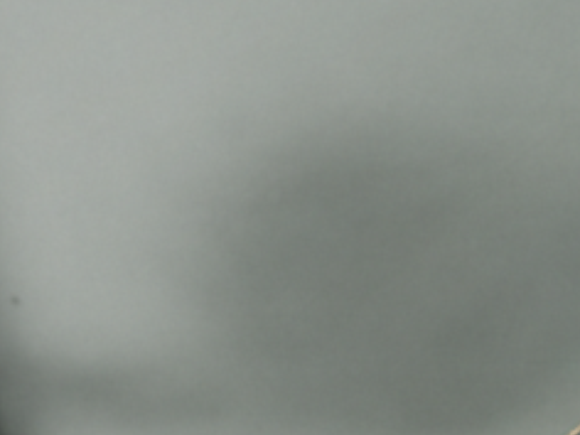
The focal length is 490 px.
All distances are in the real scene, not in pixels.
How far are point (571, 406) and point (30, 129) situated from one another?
0.19 meters

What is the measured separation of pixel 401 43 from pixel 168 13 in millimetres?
54

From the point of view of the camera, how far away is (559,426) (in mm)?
151

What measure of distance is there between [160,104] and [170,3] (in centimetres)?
2.4

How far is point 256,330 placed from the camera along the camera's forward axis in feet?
0.42

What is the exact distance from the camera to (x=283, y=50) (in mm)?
109

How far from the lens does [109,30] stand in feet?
0.34

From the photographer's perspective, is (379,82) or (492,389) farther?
(492,389)

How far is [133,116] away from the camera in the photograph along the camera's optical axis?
0.360 feet

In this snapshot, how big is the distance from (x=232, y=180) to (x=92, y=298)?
0.161ft

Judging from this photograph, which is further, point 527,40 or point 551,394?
point 551,394

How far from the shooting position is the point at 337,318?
12.9cm

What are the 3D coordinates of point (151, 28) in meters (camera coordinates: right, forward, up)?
(-0.030, 0.105, 0.044)

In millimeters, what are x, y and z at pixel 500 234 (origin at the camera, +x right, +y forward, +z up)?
(58, 127, -3)

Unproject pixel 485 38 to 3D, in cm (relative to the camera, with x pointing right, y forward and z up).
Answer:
(5.1, 11.3, 4.5)

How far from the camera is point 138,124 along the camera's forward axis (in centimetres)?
11.0

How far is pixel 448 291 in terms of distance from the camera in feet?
0.43

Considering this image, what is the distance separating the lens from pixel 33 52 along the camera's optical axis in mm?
102

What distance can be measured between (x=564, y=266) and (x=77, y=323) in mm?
142

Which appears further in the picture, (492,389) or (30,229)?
(492,389)

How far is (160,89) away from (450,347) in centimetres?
10.5
